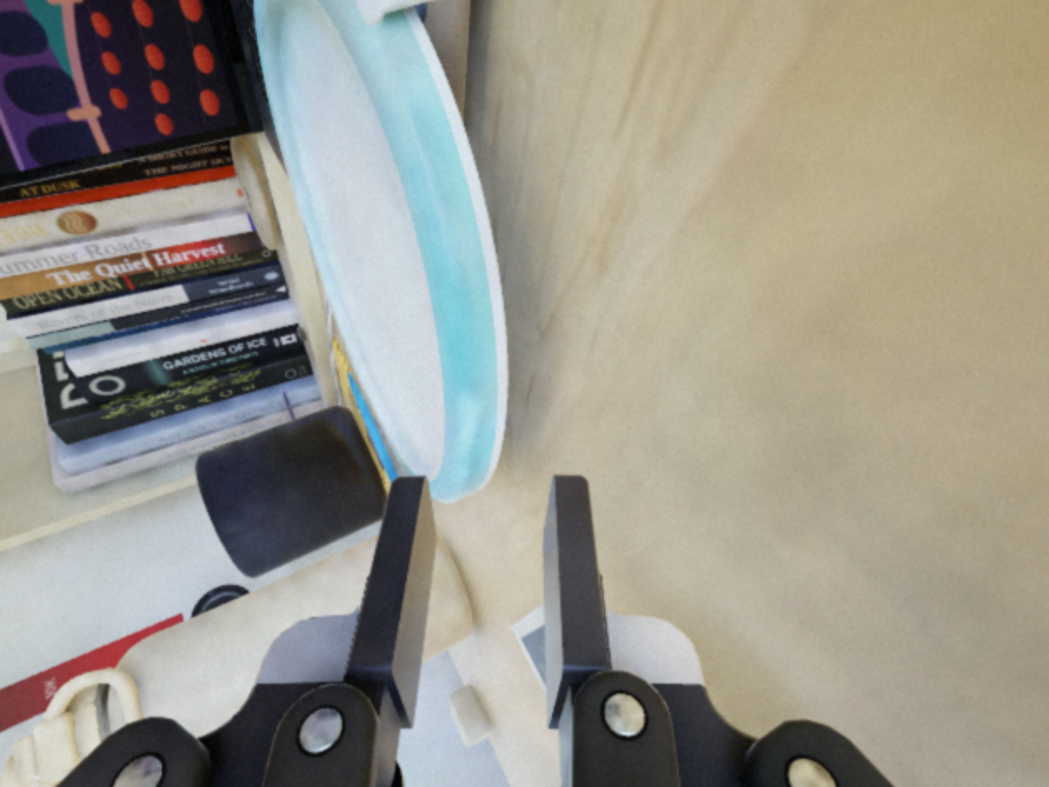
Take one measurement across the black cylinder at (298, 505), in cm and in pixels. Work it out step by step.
Physical size: about 13.0 cm
Edge pixels: (264, 430), (318, 548)
Apparent size = sqrt((318 - 264)^2 + (548 - 430)^2) = 130 px
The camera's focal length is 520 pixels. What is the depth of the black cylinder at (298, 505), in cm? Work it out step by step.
Depth = focal length * physical size / apparent size = 520 * 13.0 / 130 = 52.0 cm
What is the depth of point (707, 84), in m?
0.07
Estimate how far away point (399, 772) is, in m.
0.08
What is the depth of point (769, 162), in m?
0.07
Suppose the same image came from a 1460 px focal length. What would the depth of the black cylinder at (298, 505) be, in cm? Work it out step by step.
Depth = focal length * physical size / apparent size = 1460 * 13.0 / 130 = 146.0 cm
